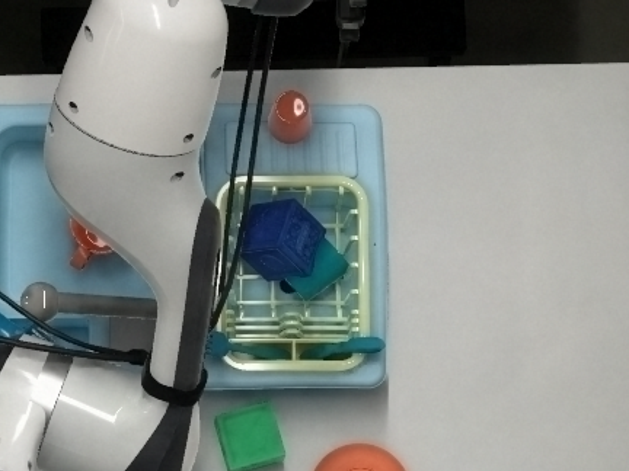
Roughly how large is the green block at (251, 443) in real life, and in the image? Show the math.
True size ≈ 5.8 cm
Opposite edges: (241, 408), (258, 467)
Apparent size = sqrt((258 - 241)^2 + (467 - 408)^2) = 61 px
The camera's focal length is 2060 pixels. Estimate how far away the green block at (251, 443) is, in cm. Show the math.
Depth = focal length * true size / apparent size = 2060 * 5.8 / 61 = 195.9 cm
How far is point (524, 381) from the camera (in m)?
1.975
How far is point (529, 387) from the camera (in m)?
1.974
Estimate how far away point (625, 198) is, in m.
2.004
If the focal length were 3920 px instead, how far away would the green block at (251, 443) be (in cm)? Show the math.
Depth = focal length * true size / apparent size = 3920 * 5.8 / 61 = 372.7 cm
